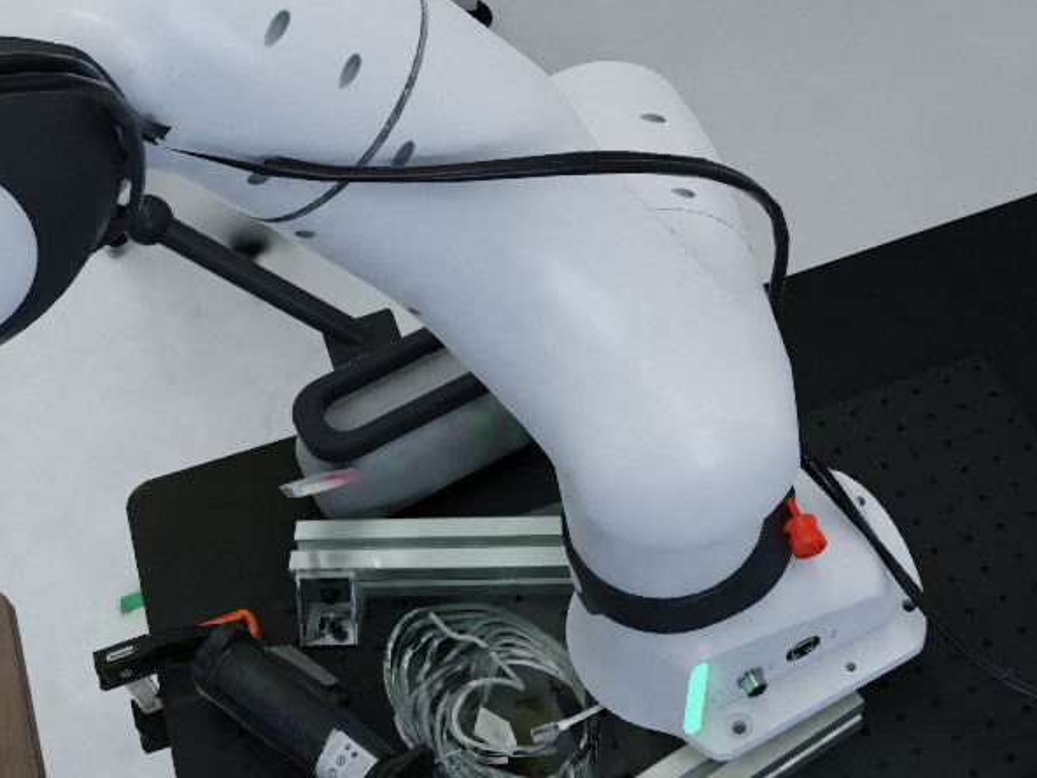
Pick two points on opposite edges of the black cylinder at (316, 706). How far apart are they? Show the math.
Real size ≈ 5.6 cm
Edges: (283, 753), (337, 678)
Size in the image = sqrt((337 - 283)^2 + (753 - 678)^2) = 92 px
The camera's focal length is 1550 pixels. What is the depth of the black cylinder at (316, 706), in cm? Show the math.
Distance = focal length * real size / size in the image = 1550 * 5.6 / 92 = 94.3 cm
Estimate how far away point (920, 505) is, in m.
1.081
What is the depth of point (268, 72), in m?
0.509
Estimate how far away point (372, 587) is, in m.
1.062
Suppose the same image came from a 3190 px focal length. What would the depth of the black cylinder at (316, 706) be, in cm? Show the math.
Distance = focal length * real size / size in the image = 3190 * 5.6 / 92 = 194.2 cm
